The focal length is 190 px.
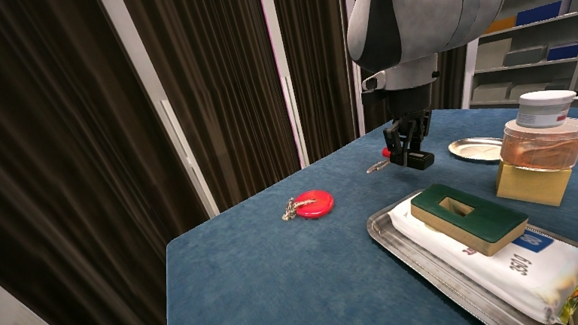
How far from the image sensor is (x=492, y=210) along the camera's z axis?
25.0cm

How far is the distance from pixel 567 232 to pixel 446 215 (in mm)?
188

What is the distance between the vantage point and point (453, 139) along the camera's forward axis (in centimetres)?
59.9

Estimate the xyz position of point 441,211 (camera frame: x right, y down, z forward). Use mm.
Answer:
(214, 68, 271)

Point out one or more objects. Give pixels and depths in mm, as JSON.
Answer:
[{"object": "yellow cube", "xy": [536, 190], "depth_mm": 324}, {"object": "small white jar", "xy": [525, 115], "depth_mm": 303}, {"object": "metal plate", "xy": [469, 147], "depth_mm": 531}, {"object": "clear plastic tub", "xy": [537, 161], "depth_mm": 301}]

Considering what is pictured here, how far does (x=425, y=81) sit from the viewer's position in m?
0.339

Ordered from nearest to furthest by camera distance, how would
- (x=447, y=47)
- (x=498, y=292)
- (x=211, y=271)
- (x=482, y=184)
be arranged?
(x=498, y=292) → (x=447, y=47) → (x=211, y=271) → (x=482, y=184)

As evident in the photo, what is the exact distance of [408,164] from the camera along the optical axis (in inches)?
16.88

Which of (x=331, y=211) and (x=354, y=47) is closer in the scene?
(x=354, y=47)

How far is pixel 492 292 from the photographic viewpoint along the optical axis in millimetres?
227

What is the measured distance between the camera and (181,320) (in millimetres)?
294

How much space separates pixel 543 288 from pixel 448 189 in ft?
0.453

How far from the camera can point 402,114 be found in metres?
0.380

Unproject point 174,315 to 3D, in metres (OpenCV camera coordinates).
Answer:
(-0.181, 0.242, 0.304)

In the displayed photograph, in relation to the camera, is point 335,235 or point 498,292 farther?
point 335,235

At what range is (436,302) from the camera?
239 mm

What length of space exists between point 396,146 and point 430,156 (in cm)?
8.3

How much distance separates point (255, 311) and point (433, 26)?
0.441 metres
